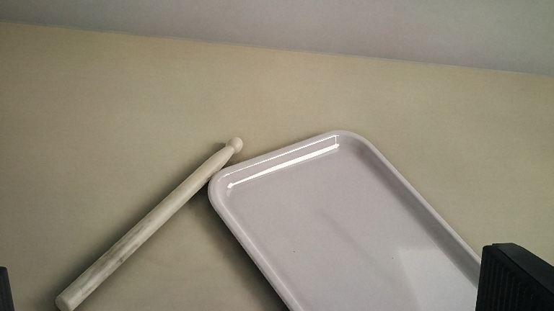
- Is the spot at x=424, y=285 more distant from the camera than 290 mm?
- Yes.
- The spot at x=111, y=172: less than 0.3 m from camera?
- No.
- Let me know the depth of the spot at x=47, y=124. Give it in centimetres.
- 54.3 cm.
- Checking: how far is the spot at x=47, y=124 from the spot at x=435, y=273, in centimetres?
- 36.0 cm.
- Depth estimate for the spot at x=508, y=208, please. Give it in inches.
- 25.7 in.
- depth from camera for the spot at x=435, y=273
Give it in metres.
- 0.558 m.
